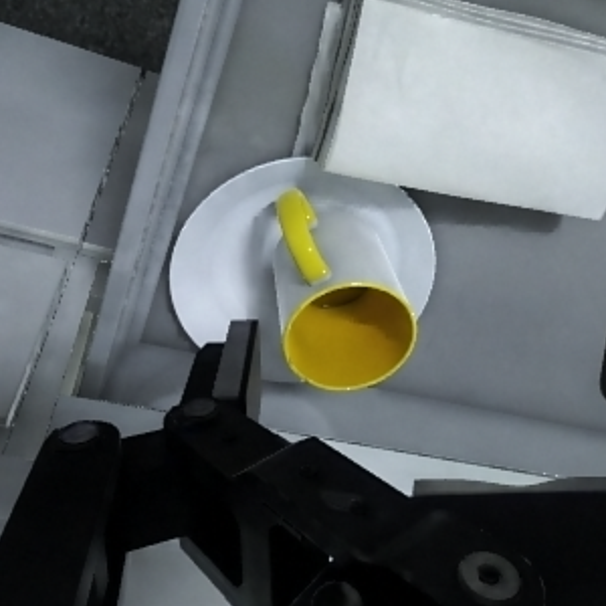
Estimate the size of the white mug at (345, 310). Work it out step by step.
Real size ~ 12.1 cm
Endpoints: (334, 210), (355, 389)
Apparent size = sqrt((355 - 334)**2 + (389 - 210)**2) = 180 px
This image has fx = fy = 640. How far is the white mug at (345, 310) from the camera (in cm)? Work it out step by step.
Depth = focal length * real size / apparent size = 640 * 12.1 / 180 = 43.0 cm
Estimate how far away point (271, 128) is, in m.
0.413
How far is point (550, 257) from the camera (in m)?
0.499
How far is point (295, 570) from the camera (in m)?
0.093
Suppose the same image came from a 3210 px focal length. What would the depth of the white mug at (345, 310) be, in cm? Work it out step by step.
Depth = focal length * real size / apparent size = 3210 * 12.1 / 180 = 215.8 cm
